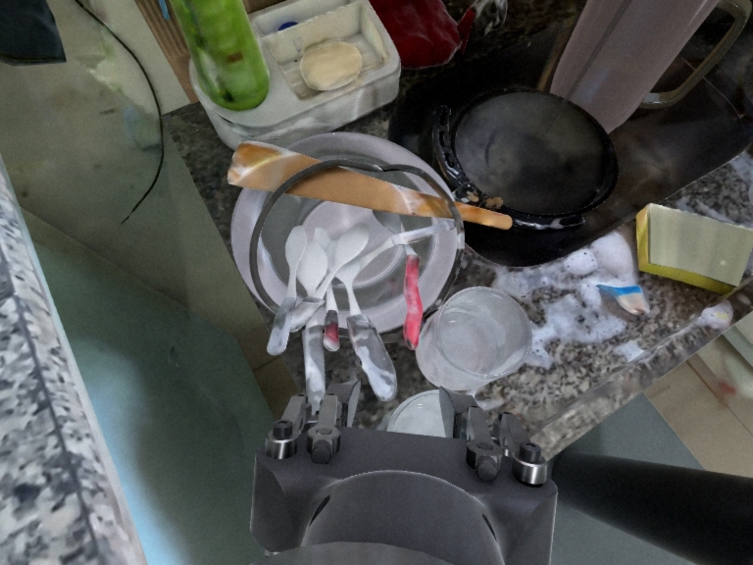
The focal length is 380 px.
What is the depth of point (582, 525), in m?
0.856
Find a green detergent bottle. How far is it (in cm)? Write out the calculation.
Pixel: (231, 82)
Opposite edges: (193, 61), (255, 37)
Apparent span = sqrt((255 - 193)**2 + (61 - 37)**2) = 66 px
Real span ~ 6.3 cm
Depth = focal length * real span / apparent span = 380 * 6.3 / 66 = 36.3 cm
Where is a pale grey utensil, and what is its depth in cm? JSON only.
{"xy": [297, 244], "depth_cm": 38.4}
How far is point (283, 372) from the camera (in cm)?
122.0
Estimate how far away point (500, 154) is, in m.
0.537
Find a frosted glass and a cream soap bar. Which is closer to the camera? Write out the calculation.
Frosted glass: at (470, 322), depth ~ 34.4 cm
Cream soap bar: at (339, 68), depth ~ 41.5 cm
Depths: 34.4 < 41.5
Answer: frosted glass
